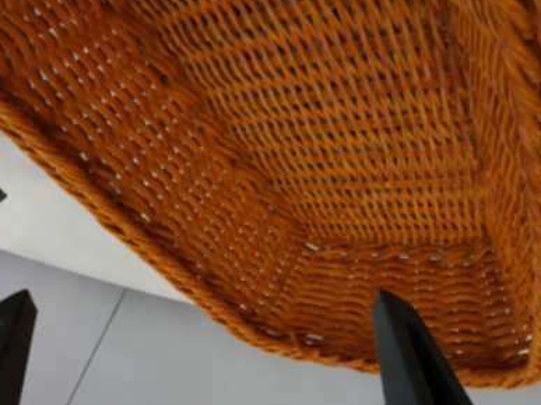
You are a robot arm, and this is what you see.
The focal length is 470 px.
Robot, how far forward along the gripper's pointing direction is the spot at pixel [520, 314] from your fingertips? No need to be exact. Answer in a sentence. Along the gripper's pointing direction, the spot at pixel [520, 314] lies ahead of the fingertips by 5cm.
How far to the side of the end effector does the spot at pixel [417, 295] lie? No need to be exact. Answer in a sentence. Laterally, the spot at pixel [417, 295] lies away from the gripper tips by 12cm right.
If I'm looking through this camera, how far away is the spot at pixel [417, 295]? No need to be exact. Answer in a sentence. As far as I can tell, the spot at pixel [417, 295] is 24cm from the camera.
